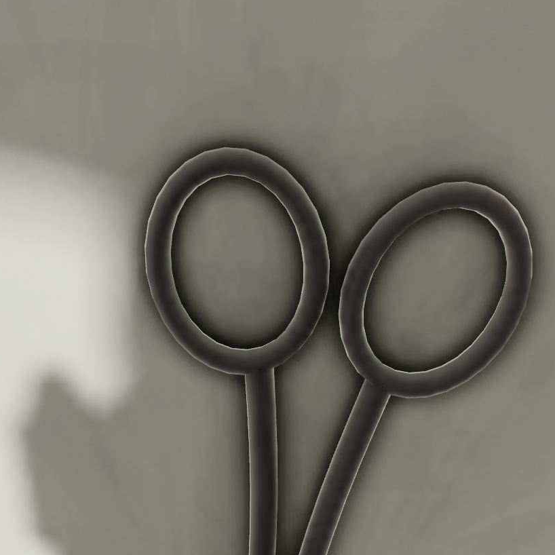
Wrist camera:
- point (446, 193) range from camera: 104mm.
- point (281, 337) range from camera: 115mm.
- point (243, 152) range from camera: 105mm.
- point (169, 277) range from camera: 112mm.
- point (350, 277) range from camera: 110mm.
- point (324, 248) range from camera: 109mm.
